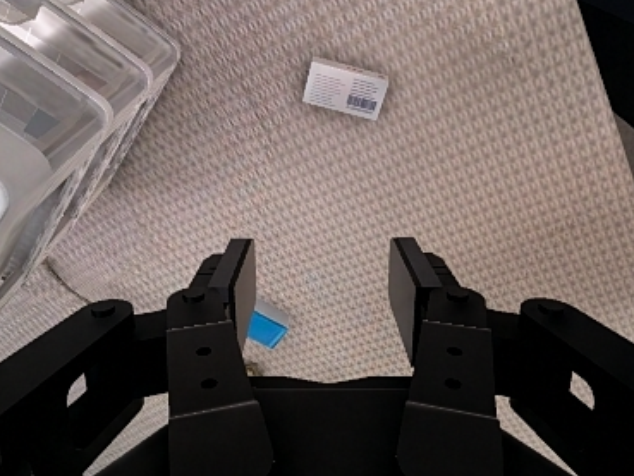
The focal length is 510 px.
Measured along its longest side, the small white box at [356, 90] is about 55 mm.
In reality, the small white box at [356, 90] is 33 mm wide.
The depth at the small white box at [356, 90] is 358 mm.
